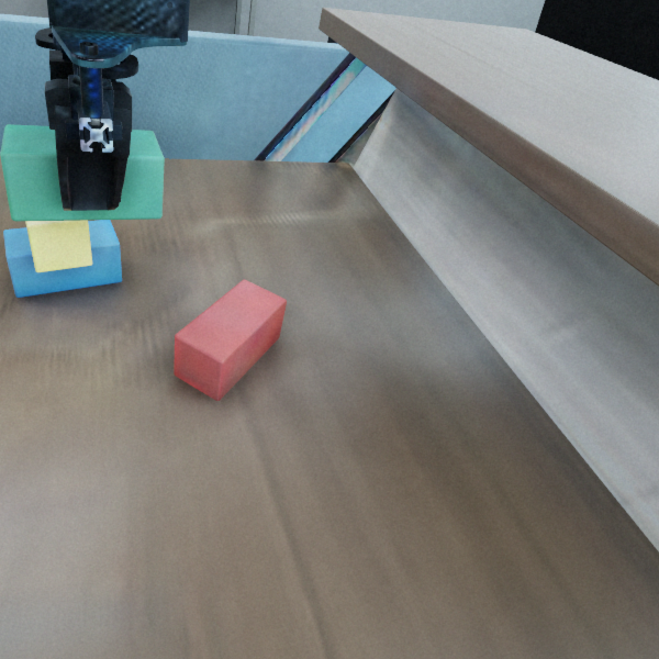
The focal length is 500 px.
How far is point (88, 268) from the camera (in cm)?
29.6
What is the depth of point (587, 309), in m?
0.246
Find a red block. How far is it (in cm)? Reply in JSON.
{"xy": [232, 322], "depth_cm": 25.3}
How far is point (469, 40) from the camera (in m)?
0.374
